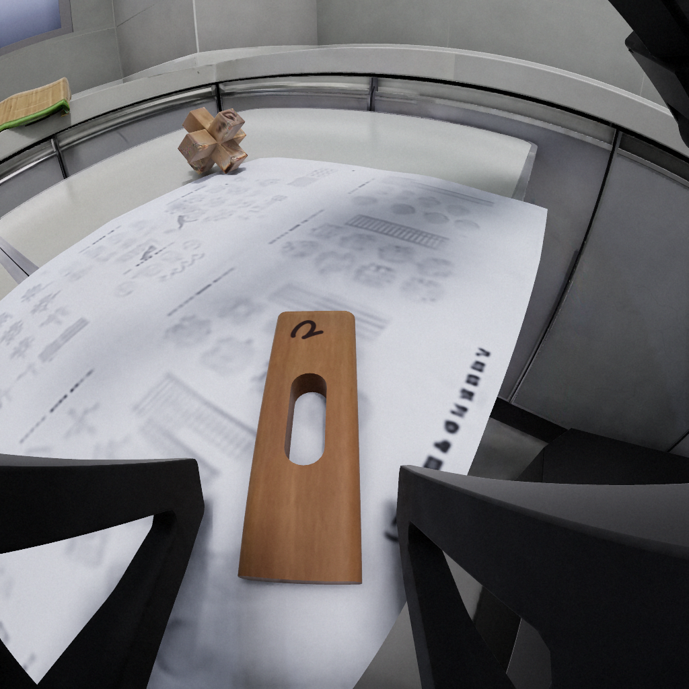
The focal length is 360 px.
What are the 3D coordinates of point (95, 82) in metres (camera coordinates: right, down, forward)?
(-0.851, -0.898, 0.771)

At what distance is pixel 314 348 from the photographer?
11.5cm

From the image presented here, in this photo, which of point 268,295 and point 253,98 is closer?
point 268,295

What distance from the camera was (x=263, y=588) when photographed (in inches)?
2.77

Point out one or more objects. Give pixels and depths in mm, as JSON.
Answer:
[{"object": "wooden burr stick", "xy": [323, 526], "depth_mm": 75}, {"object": "light tan board", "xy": [37, 112], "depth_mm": 355}, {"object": "wooden burr puzzle", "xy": [202, 143], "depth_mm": 247}]

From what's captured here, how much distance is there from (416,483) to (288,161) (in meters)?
0.318

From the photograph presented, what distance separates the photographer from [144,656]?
0.125 ft

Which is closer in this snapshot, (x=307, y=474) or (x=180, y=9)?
(x=307, y=474)

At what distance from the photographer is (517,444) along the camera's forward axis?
838mm

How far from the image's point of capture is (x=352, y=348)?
11.6cm

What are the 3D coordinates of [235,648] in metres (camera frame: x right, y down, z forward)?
(-0.025, 0.070, 0.059)

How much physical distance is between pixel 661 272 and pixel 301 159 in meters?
0.578

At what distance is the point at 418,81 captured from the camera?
0.490m

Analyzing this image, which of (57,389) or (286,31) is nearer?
(57,389)

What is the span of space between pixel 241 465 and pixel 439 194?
22.2 cm

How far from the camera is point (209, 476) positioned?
0.304ft

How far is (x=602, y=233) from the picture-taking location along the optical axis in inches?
17.79

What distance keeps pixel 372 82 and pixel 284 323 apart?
623mm
